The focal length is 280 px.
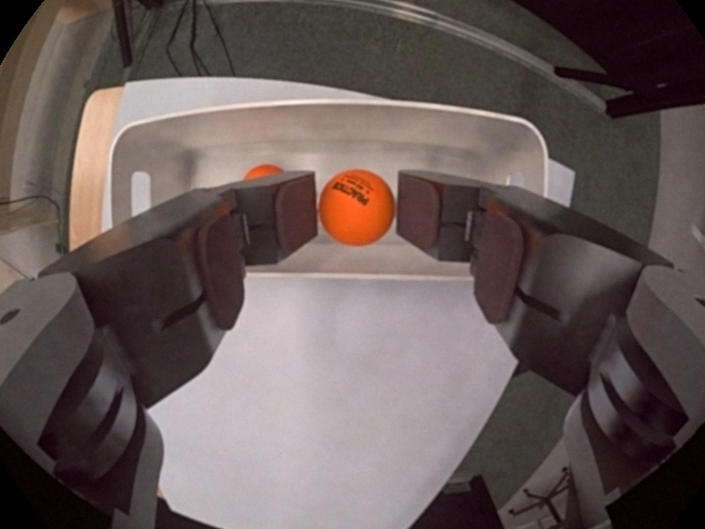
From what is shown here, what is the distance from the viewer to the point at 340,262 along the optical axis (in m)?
0.169

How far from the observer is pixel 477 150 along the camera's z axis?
0.202 metres

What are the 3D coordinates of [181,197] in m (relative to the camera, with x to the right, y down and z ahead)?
(-0.058, -0.022, 0.082)

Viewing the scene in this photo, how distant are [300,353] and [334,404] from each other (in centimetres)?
7.4

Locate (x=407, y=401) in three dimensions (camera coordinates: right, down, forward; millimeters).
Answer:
(60, 153, 284)

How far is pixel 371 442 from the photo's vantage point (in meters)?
0.300

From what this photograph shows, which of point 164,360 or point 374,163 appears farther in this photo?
point 374,163

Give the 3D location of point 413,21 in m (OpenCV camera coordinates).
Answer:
(0.212, -0.871, 0.728)

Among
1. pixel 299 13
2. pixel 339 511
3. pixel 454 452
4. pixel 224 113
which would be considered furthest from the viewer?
pixel 299 13

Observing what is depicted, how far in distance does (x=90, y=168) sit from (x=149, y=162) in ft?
0.643

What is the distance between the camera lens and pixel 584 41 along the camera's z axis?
58.8 centimetres

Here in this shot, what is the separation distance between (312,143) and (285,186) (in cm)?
12.3

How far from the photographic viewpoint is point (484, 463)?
1.245m

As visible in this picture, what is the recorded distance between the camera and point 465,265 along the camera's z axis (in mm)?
172

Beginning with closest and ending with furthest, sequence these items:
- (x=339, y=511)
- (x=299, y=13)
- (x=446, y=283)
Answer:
(x=446, y=283)
(x=339, y=511)
(x=299, y=13)

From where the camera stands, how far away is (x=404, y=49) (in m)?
0.771

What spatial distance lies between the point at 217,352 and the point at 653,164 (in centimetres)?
199.6

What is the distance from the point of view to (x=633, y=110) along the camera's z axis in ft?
2.003

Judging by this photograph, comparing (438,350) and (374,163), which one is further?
(438,350)

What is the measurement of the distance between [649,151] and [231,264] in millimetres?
1897

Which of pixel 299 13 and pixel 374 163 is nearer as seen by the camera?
pixel 374 163

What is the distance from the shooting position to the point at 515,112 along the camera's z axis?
2.689ft

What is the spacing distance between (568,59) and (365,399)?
1.481 m
